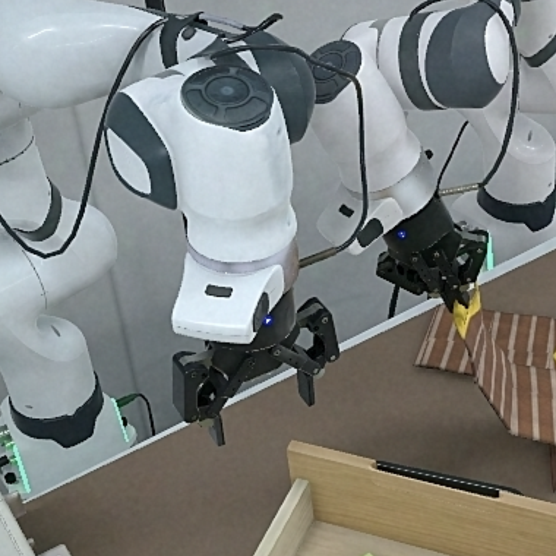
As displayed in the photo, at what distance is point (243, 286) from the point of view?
1029 millimetres

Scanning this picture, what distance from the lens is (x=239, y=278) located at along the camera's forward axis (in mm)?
1034

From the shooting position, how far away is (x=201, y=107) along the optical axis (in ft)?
3.175

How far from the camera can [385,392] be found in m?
1.756

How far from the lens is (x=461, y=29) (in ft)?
4.109

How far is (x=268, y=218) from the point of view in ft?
3.326

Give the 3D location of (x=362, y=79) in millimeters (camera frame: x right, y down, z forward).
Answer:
(79, -186, 1235)

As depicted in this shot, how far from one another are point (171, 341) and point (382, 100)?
136.7 cm

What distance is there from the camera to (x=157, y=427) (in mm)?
2659

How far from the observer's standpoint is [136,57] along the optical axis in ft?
3.969

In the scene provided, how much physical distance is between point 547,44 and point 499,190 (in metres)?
0.277

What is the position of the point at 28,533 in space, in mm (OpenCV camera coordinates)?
(-299, 307, 1636)

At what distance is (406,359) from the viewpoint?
1.802 m

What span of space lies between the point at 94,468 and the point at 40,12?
701 millimetres

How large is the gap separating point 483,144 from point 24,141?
0.761 meters

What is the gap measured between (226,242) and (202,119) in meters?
0.106

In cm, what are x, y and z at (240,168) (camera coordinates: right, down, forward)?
(-2.7, -8.0, 97.5)

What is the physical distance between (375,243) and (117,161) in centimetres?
165.9
